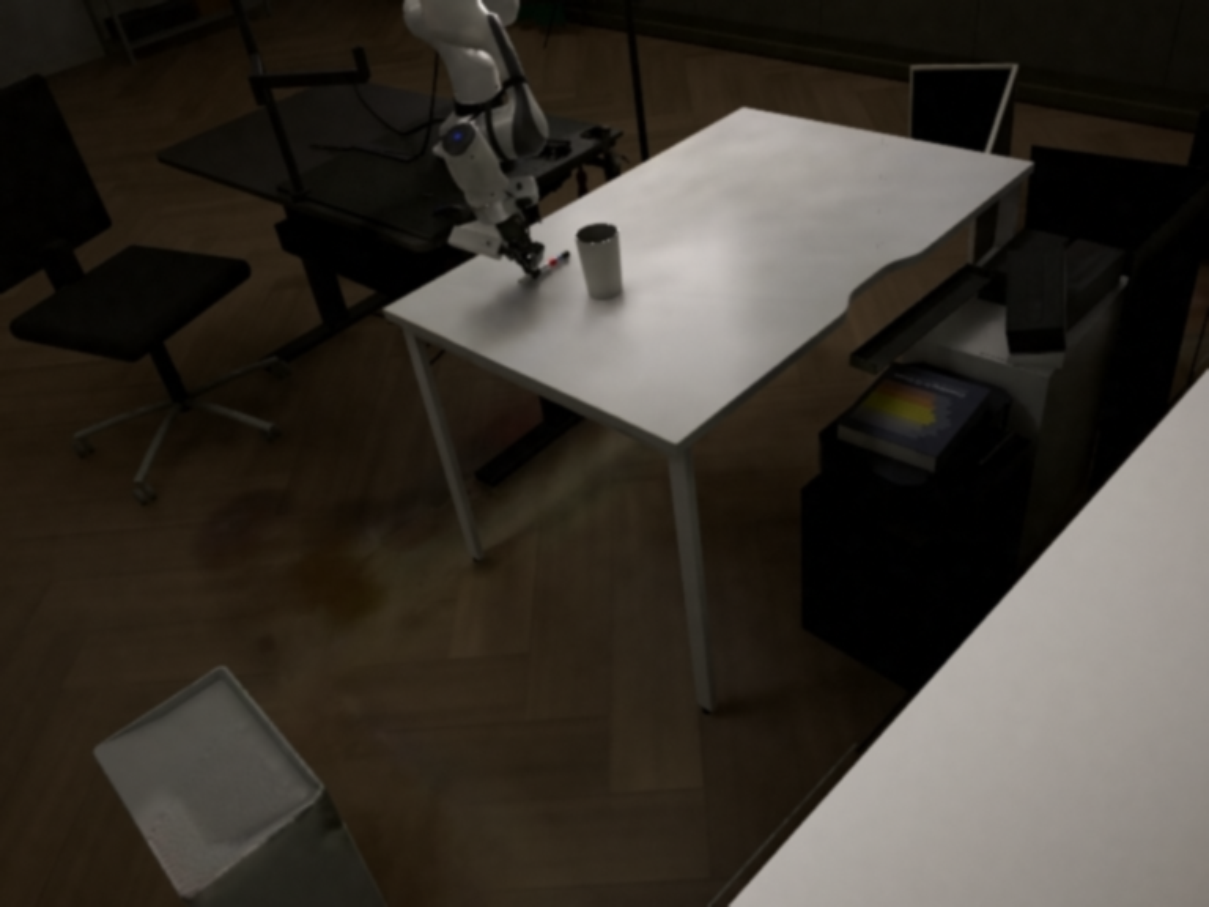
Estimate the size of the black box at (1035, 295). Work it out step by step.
Physical span ≈ 21.1 cm
Edges: (1035, 247), (1035, 351)
Apparent span = 351 - 247 = 104 px
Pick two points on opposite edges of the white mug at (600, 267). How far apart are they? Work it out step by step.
Physical span ≈ 15.0 cm
Edges: (595, 223), (604, 300)
Apparent span = √((604 - 595)² + (300 - 223)²) = 78 px
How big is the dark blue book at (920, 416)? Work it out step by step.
Physical span ≈ 20.9 cm
Edges: (861, 396), (967, 433)
Apparent span = √((967 - 861)² + (433 - 396)²) = 112 px
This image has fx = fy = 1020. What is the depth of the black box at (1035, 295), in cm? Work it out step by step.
Depth = focal length · physical span / apparent span = 1020 · 21.1 / 104 = 206.9 cm
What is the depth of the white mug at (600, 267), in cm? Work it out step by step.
Depth = focal length · physical span / apparent span = 1020 · 15.0 / 78 = 196.2 cm
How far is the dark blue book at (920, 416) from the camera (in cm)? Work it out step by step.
Depth = focal length · physical span / apparent span = 1020 · 20.9 / 112 = 190.3 cm
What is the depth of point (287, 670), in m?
2.337
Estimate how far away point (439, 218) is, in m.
2.279
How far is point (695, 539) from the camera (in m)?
1.783
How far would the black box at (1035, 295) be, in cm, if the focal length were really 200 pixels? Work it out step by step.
Depth = focal length · physical span / apparent span = 200 · 21.1 / 104 = 40.6 cm
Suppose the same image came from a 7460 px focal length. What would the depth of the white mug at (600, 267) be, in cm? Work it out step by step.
Depth = focal length · physical span / apparent span = 7460 · 15.0 / 78 = 1434.6 cm
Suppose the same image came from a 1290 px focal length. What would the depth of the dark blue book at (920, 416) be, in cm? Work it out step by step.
Depth = focal length · physical span / apparent span = 1290 · 20.9 / 112 = 240.7 cm
